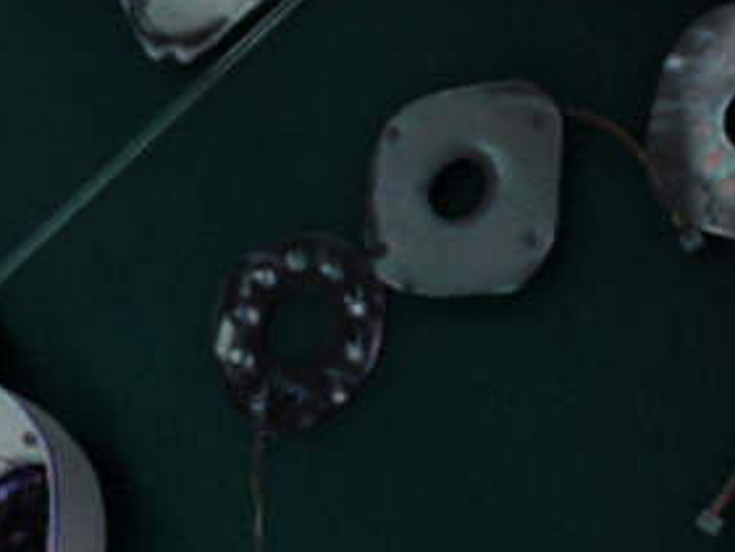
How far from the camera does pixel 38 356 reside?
0.406 m

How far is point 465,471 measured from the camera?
322 millimetres

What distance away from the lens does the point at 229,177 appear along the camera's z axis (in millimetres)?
389

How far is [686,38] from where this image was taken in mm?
312

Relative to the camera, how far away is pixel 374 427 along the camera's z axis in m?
0.339

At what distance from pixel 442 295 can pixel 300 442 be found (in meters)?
0.057

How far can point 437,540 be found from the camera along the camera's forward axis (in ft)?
1.050

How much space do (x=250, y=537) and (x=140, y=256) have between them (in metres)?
0.097

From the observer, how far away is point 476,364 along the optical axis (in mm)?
329

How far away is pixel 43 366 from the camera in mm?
403

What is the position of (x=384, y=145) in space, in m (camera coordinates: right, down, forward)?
(0.005, -0.035, 0.354)

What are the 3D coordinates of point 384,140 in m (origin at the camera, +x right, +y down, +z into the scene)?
(0.005, -0.037, 0.355)

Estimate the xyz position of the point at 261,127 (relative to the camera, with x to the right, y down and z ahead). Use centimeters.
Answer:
(-3.1, -4.4, 38.8)

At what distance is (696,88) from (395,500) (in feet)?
0.424

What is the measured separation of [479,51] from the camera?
357mm
